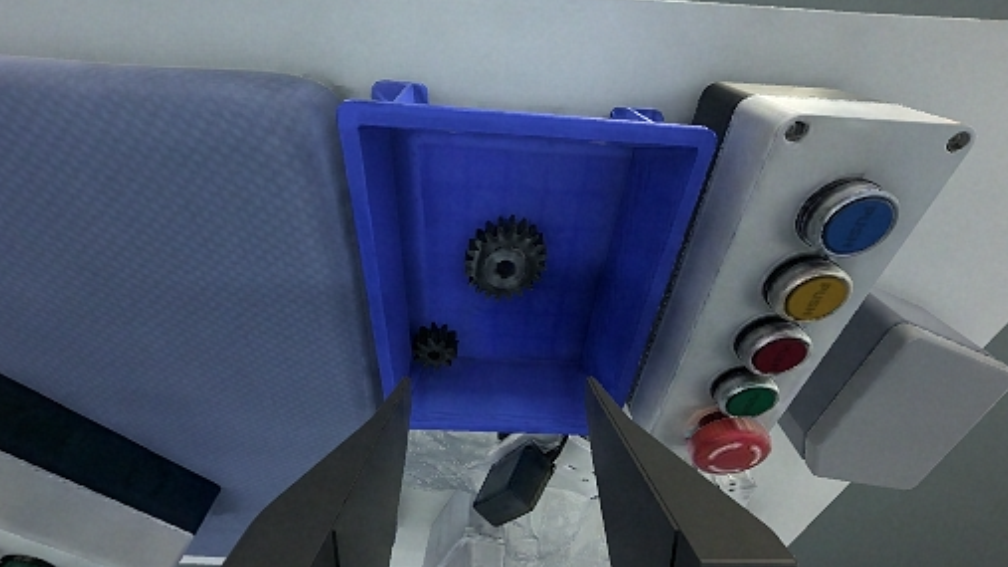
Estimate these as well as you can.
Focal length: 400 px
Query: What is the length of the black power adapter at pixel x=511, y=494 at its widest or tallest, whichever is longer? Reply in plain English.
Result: That's around 68 millimeters.
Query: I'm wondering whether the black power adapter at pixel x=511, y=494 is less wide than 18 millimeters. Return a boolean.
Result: False
